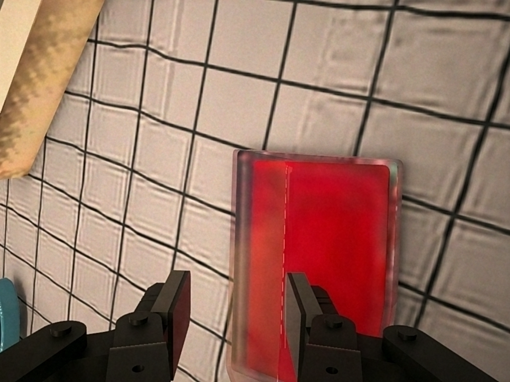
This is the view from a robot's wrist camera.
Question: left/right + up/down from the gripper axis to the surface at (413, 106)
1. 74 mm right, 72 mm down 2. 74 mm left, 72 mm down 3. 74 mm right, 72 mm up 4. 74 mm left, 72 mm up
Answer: 3

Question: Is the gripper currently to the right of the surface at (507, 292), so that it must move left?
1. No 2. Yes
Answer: 1

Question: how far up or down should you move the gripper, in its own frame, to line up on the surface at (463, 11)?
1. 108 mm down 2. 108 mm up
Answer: 2

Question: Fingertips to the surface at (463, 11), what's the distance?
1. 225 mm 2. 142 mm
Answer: 2

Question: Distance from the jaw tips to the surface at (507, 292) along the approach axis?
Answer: 9 mm

